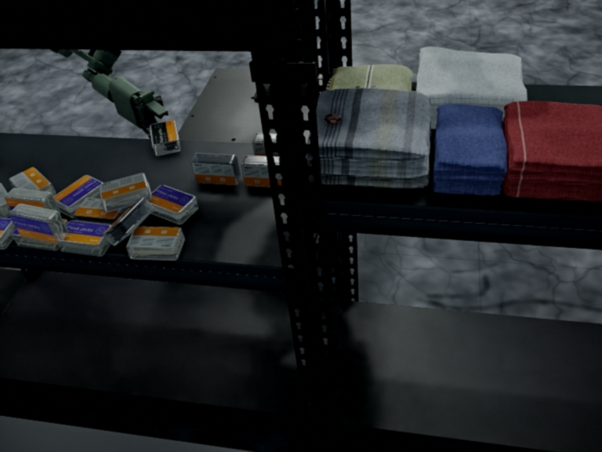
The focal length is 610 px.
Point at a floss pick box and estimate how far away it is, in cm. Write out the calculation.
Position in the image: (20, 242)
Edge pixels: (11, 234), (51, 250)
Apparent size = √((51 - 11)² + (250 - 234)²) = 43 px
True size ≈ 7.7 cm
Distance from the camera = focal length · true size / apparent size = 610 · 7.7 / 43 = 109.2 cm
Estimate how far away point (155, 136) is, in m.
1.278
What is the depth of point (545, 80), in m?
2.450
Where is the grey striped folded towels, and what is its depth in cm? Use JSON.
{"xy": [404, 115], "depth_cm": 90.1}
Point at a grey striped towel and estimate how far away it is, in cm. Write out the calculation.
Position in the image: (422, 168)
Edge pixels: (326, 173), (428, 158)
Apparent size = √((428 - 326)² + (173 - 158)²) = 103 px
True size ≈ 14.9 cm
Distance from the camera = focal length · true size / apparent size = 610 · 14.9 / 103 = 88.2 cm
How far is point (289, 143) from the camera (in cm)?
83.0
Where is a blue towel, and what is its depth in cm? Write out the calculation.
Position in the image: (467, 171)
Edge pixels: (434, 148), (507, 151)
Apparent size = √((507 - 434)² + (151 - 148)²) = 73 px
True size ≈ 10.0 cm
Distance from the camera = focal length · true size / apparent size = 610 · 10.0 / 73 = 83.6 cm
